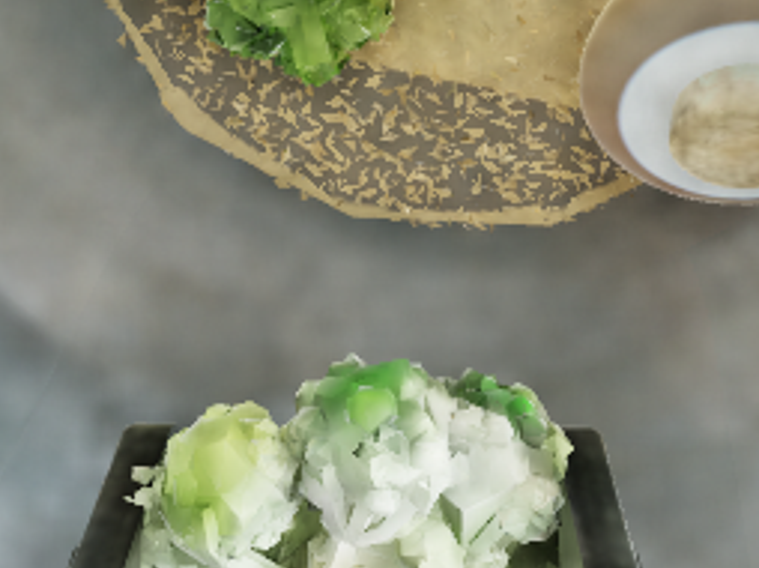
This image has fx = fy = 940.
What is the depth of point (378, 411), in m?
0.11
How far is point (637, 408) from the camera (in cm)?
20.3
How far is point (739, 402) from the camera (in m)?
0.19
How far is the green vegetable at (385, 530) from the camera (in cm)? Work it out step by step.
Actual size ≈ 5.6 cm
Edge pixels: (128, 501), (558, 551)
Apparent size = √((558 - 128)² + (551 - 501)²) = 433 px
Depth = focal length × actual size / apparent size = 940 × 5.6 / 433 = 12.2 cm
